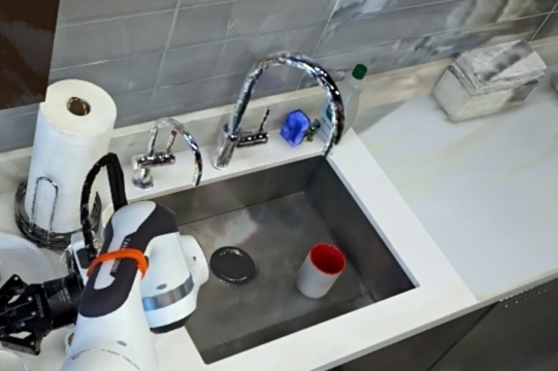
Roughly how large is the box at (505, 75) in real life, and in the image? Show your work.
Real size ≈ 29.6 cm
Edges: (432, 92), (546, 66)
Size in pixels = √((546 − 432)² + (92 − 66)²) = 117 px
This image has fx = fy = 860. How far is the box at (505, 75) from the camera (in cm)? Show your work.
Distance = focal length × real size / size in pixels = 860 × 29.6 / 117 = 217.6 cm
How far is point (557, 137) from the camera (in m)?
2.336
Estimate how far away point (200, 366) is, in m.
1.654
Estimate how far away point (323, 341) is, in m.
1.760
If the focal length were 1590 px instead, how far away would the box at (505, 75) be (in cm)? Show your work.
Distance = focal length × real size / size in pixels = 1590 × 29.6 / 117 = 402.3 cm
